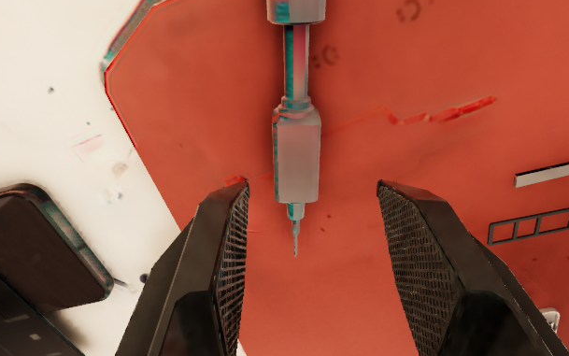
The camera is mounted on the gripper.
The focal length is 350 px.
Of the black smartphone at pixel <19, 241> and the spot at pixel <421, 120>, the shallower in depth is the spot at pixel <421, 120>.
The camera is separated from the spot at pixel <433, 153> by 14.2 cm.
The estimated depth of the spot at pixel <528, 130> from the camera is 13.7 cm.
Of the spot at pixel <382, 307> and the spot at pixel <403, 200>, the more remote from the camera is the spot at pixel <382, 307>.
